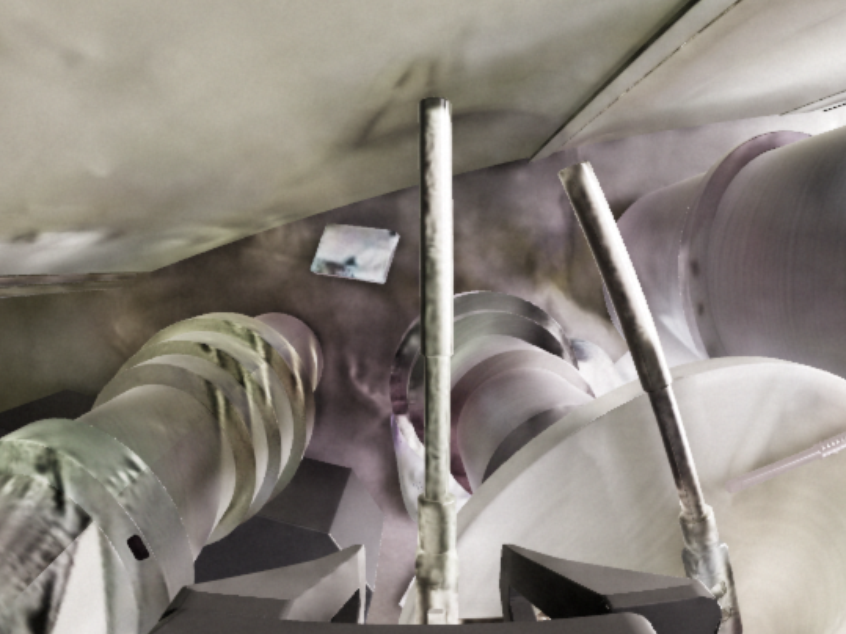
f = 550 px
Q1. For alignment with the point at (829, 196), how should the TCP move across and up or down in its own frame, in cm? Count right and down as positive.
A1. 28.5, -14.7

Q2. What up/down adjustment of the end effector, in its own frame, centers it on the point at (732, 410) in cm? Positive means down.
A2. -4.1

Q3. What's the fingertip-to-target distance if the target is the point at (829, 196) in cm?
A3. 36.7

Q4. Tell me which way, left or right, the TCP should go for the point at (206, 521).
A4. left

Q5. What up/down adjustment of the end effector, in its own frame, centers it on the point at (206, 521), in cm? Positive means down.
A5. 6.2

